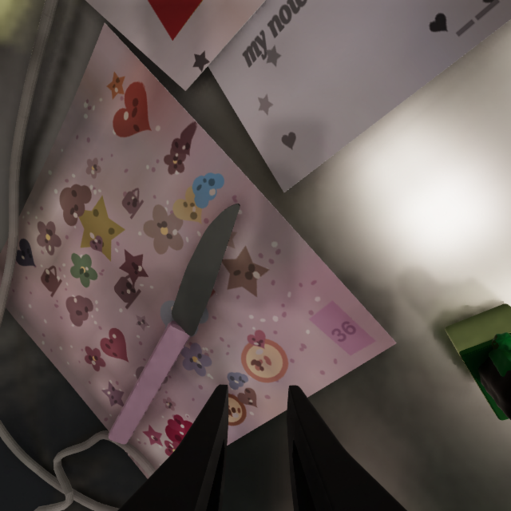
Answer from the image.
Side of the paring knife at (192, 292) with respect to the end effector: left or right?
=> left
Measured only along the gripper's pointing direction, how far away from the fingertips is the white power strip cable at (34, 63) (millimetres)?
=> 138mm
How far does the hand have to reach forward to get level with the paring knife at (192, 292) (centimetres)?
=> 8.6cm
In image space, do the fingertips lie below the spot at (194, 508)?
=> no
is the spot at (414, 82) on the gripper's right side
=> yes
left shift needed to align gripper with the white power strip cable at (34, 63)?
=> yes
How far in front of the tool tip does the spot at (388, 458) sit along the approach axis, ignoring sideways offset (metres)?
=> 0.042m
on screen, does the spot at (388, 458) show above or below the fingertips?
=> below
